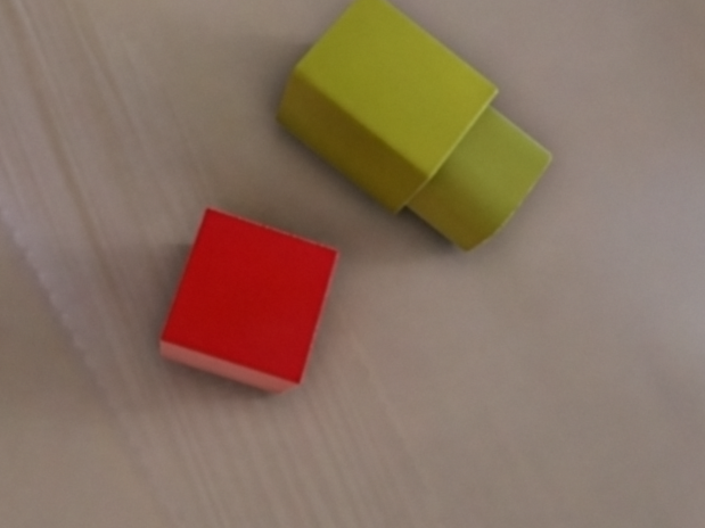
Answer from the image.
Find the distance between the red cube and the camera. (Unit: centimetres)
Approximately 16.8 cm.
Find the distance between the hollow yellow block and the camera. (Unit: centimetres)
Approximately 18.6 cm.
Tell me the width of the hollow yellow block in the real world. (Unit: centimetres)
Approximately 4.1 cm.
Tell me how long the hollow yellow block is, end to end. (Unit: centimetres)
Approximately 6.1 cm.
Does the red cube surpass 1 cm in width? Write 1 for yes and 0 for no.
1
